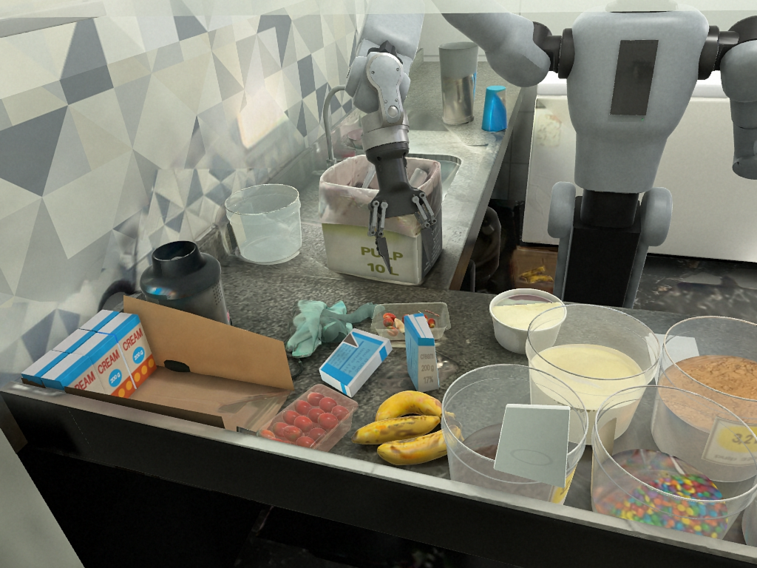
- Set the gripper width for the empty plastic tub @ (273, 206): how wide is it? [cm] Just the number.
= 16.6
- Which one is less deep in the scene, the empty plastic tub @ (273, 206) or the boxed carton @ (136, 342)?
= boxed carton
